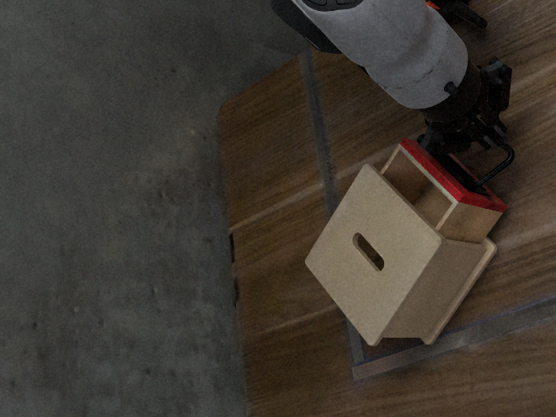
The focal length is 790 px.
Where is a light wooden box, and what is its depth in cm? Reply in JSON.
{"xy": [396, 272], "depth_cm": 86.6}
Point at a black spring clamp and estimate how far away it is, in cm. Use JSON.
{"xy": [457, 1], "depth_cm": 99.9}
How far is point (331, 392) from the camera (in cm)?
104.1
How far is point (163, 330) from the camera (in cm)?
109.7
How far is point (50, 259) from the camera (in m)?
1.015
